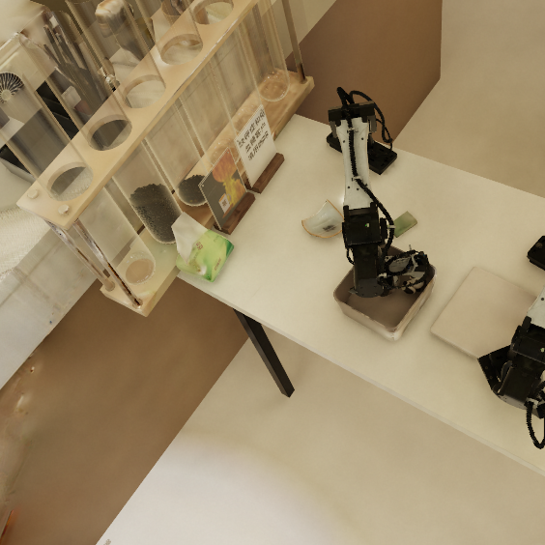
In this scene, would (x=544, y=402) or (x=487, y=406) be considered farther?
(x=487, y=406)

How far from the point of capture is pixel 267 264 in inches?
60.88

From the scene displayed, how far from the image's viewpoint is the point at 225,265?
1572 millimetres

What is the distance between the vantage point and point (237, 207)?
1.633m

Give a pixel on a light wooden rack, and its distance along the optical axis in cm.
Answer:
[211,36], 141.2 cm

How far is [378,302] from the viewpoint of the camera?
141.9 cm

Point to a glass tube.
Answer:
(31, 116)

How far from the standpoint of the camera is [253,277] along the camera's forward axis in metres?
1.534

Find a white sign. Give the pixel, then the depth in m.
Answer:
(255,165), 1.635 m

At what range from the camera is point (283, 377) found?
2.241 m

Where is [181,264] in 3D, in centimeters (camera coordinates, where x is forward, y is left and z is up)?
(152.5, 22.7, 2.0)

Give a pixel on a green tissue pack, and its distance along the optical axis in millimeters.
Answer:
[196, 251], 1516 millimeters

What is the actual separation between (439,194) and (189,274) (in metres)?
0.661

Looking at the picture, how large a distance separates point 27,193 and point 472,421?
1020 mm

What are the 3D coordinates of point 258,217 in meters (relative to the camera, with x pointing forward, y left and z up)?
(1.629, 0.037, 0.144)

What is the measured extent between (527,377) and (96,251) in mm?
889

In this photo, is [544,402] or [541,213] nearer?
[544,402]

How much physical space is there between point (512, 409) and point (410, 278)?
370 mm

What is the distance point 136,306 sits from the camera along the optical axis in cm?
152.1

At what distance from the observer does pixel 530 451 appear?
3.886 ft

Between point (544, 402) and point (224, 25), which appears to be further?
point (224, 25)
